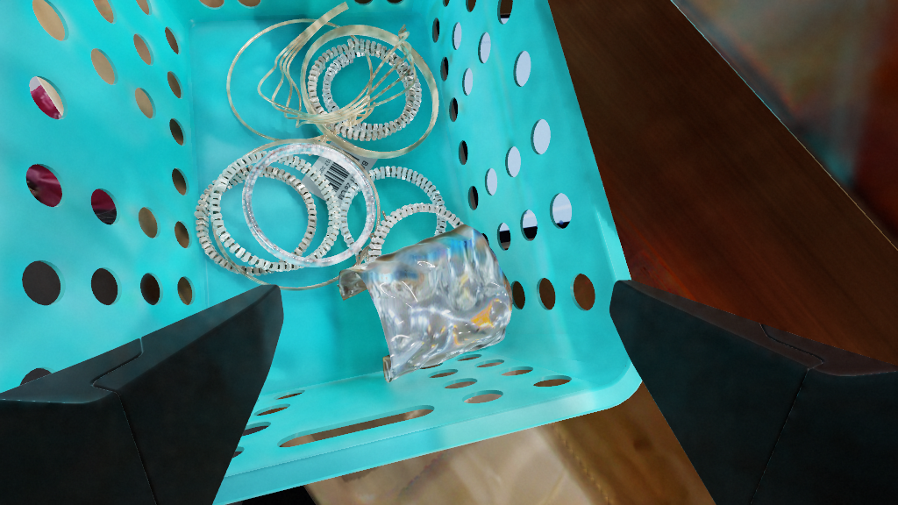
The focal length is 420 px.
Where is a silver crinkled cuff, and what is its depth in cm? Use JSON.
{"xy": [463, 285], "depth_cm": 20.0}
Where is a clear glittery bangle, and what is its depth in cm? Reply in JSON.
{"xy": [253, 225], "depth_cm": 20.7}
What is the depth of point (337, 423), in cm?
14.9
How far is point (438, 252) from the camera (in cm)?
20.3
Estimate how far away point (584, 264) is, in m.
0.167
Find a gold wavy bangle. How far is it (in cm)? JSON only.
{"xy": [316, 26], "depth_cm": 27.5}
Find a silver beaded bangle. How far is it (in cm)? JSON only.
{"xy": [252, 260], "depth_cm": 21.3}
